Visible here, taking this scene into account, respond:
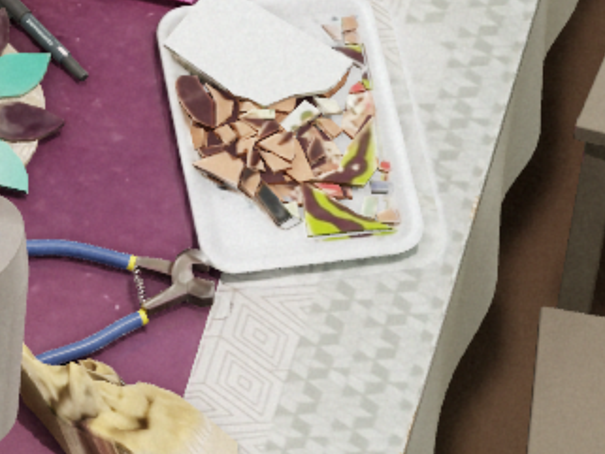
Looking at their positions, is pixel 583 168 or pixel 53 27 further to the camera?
pixel 583 168

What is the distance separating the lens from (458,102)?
4.06 m

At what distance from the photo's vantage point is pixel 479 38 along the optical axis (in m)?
4.11

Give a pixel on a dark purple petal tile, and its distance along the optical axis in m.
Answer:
[23, 127], 4.003 m

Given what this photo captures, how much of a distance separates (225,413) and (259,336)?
0.09 meters

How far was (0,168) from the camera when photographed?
3.98 metres

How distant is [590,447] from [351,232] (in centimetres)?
40.2

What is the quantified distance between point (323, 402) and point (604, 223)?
0.79 m

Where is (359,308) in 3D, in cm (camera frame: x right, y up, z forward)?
(4.9, -7.1, 392.7)

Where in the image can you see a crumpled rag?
(142,421)

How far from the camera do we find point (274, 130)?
400.9cm

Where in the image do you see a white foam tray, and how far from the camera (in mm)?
(249, 230), 3962 mm

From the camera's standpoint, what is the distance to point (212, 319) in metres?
3.91

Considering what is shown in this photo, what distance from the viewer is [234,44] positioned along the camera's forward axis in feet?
13.32

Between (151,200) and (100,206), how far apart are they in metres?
0.04

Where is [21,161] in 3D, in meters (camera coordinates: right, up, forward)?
(-0.249, 0.058, 3.981)

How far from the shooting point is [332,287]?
3.94 m

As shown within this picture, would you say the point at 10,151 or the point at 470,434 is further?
the point at 470,434

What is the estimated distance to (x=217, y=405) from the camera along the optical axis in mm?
3860

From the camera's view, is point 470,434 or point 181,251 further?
point 470,434
